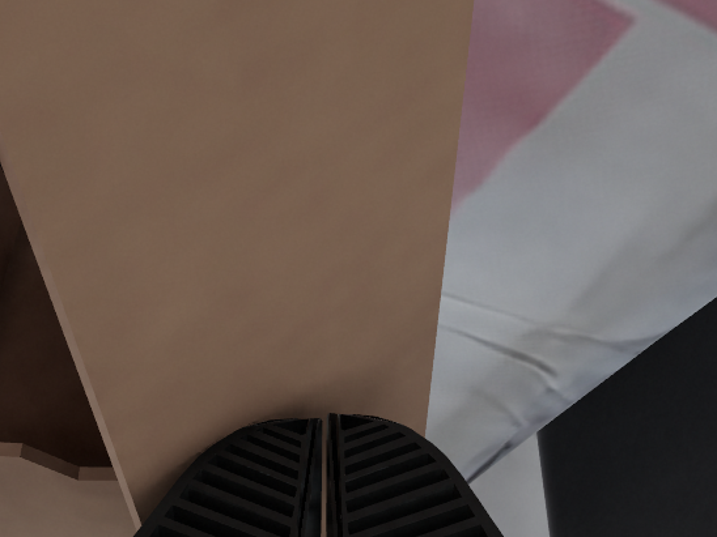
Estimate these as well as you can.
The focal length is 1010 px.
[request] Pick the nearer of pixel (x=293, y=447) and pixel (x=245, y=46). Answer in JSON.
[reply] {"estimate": "pixel (x=245, y=46)"}
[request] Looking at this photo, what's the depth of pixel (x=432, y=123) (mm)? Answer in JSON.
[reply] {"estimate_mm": 118}
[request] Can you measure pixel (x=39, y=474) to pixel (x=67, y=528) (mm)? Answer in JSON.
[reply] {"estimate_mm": 30}
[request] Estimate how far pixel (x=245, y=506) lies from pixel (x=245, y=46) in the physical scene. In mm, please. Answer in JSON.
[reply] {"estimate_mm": 54}
